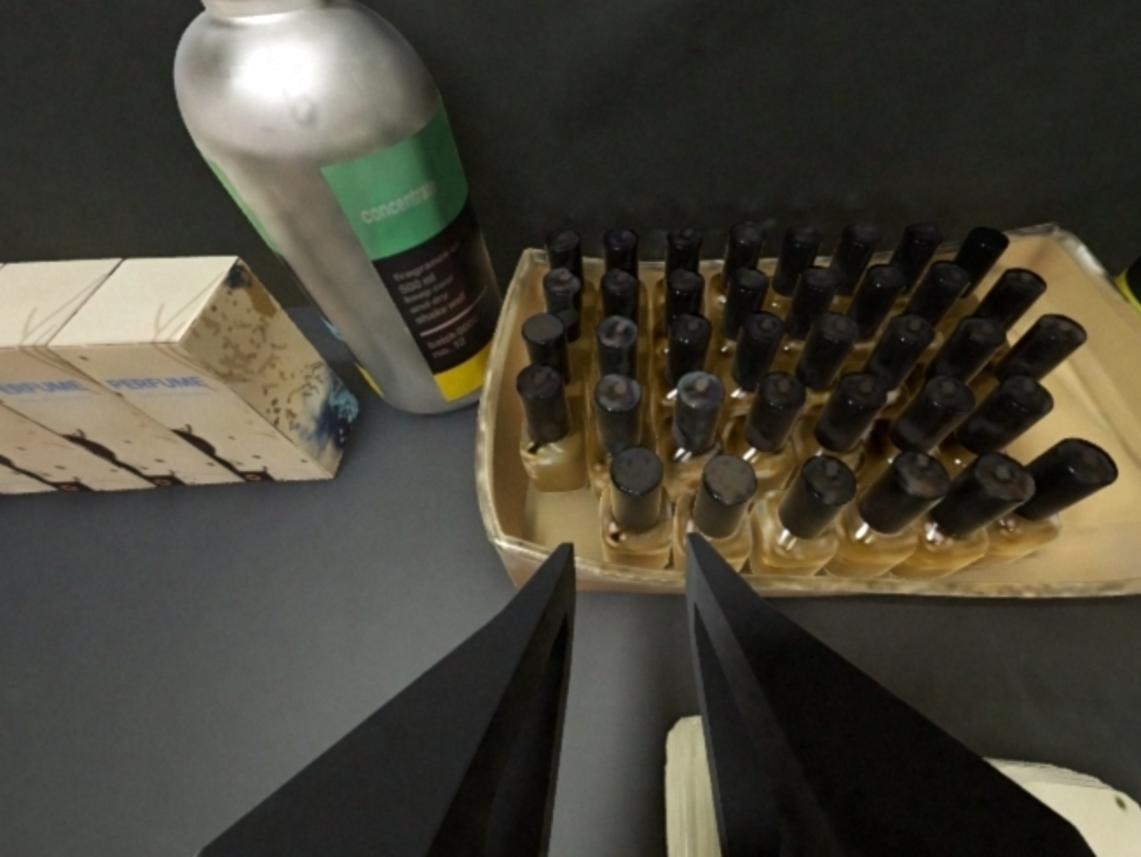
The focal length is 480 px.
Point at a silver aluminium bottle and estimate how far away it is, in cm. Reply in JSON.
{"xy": [363, 185], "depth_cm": 13.8}
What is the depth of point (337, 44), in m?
0.124
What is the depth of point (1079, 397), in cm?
22.9
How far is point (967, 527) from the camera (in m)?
0.149
